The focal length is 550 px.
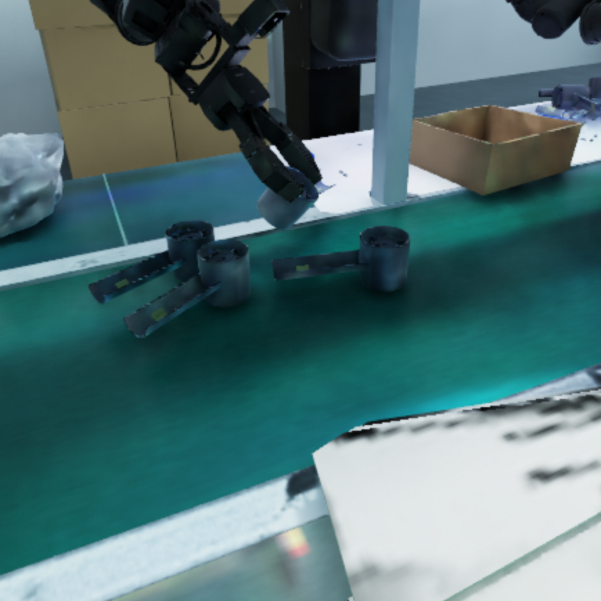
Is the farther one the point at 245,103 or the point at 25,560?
the point at 245,103

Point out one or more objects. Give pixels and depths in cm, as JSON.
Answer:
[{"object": "cardboard box", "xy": [519, 157], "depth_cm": 90.5}]

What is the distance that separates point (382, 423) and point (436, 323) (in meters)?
0.187

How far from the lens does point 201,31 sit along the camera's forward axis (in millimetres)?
682

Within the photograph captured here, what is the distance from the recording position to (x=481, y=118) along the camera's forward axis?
1.102 metres

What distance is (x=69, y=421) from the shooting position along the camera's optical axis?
51.6cm

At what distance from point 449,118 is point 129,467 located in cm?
87.9

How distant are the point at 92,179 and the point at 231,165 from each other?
26.5 centimetres

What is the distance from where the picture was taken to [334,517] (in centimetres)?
40.1

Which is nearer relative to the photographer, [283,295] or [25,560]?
[25,560]

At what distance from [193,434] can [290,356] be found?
0.135 meters

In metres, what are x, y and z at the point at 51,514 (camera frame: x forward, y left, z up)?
(0.436, 0.192, -0.164)

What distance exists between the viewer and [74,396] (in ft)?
1.784

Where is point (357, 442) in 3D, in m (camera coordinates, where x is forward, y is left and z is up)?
(0.456, -0.046, -0.113)

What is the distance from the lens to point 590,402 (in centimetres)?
48.9

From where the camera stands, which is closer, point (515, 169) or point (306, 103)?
point (515, 169)

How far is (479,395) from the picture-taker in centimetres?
53.5

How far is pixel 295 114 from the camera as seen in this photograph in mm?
1477
